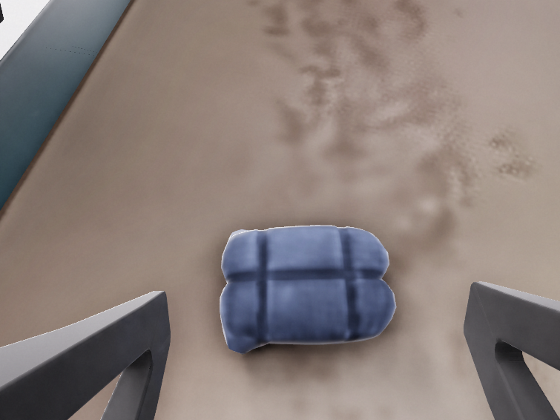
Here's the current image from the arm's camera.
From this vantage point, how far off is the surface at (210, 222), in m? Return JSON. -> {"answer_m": 0.148}
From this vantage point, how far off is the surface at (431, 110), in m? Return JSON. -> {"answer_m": 0.172}
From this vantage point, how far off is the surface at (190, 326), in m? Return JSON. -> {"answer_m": 0.131}
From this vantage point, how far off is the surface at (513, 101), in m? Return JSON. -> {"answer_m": 0.174}
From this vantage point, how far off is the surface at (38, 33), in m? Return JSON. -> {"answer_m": 0.196}
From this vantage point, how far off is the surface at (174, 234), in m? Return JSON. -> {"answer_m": 0.145}
